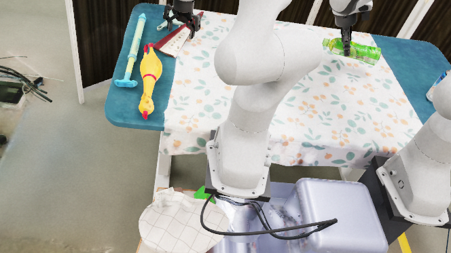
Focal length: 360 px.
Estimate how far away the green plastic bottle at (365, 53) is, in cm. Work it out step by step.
Real size ~ 10.6 cm
Edge pixels: (350, 50), (379, 57)
Apparent size = sqrt((379 - 350)**2 + (57 - 50)**2) = 30 px
Distance from the camera = focal length * real size / apparent size = 360 * 10.6 / 30 = 127.2 cm
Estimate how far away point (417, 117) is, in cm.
128.7
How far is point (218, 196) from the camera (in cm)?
130.4
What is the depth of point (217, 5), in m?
1.952
